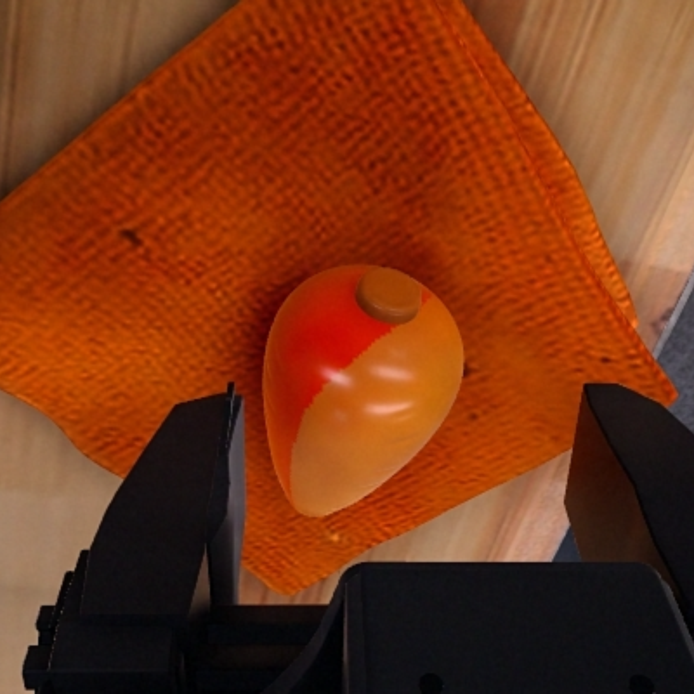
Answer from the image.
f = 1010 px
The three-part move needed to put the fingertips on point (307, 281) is 16 mm to the left, 21 mm up and 19 mm forward.
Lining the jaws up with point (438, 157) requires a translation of 5 mm to the right and 39 mm up.
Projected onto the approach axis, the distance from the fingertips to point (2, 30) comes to 36 mm.
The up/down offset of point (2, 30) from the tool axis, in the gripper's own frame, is 57 mm up.
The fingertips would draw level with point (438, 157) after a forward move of 27 mm.
